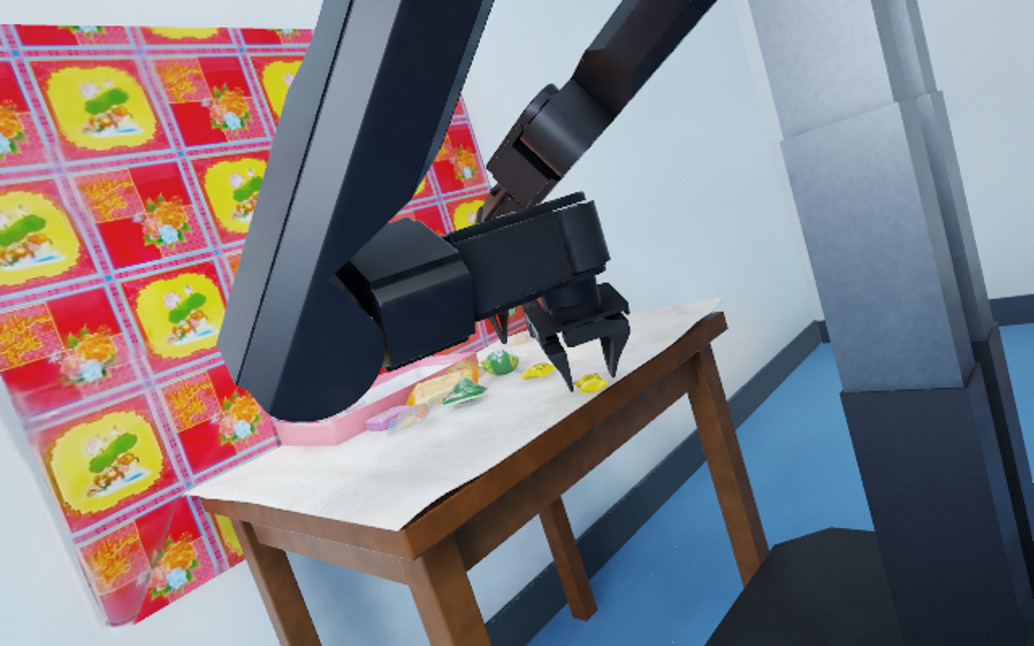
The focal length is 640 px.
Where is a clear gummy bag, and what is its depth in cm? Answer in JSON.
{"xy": [409, 420], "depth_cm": 81.5}
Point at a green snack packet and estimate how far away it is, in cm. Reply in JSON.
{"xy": [458, 396], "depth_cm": 84.0}
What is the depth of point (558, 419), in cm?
66.7
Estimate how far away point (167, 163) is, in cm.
91.4
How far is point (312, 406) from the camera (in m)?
0.472
